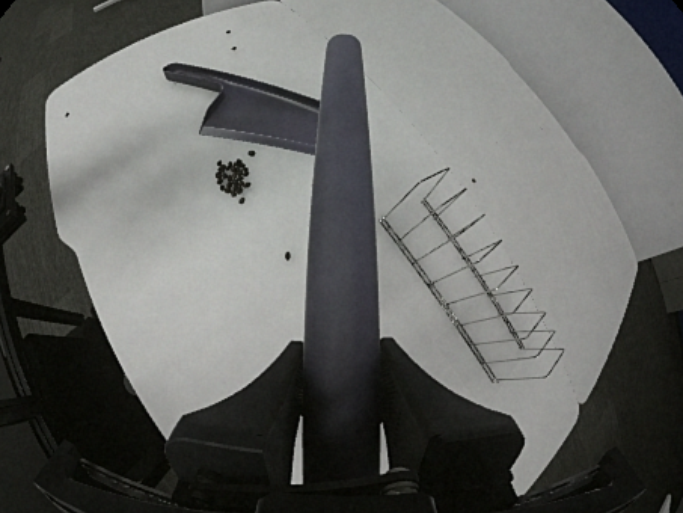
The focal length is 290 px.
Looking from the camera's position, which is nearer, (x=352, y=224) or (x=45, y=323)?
(x=352, y=224)

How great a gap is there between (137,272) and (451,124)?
23.00 inches

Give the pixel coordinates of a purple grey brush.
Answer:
[347, 343]

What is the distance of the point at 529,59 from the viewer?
2.085ft

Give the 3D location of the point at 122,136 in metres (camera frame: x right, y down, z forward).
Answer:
(-0.352, -0.198, 0.355)

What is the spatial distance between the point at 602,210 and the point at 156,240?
103.3 cm

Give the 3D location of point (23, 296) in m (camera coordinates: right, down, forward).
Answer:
(-1.490, 0.159, 0.776)

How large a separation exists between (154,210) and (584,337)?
2.661 feet

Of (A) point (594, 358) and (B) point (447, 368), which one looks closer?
(B) point (447, 368)

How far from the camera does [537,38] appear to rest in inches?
22.36

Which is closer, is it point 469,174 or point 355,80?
point 355,80

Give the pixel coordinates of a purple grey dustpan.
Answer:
(241,116)

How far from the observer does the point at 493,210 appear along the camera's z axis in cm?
47.0

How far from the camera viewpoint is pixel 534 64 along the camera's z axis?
0.63 meters

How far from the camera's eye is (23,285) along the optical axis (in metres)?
0.79

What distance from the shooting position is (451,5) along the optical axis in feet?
2.34

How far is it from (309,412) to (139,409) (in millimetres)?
921

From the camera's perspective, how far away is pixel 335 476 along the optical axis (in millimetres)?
76

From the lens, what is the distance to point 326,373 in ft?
0.30
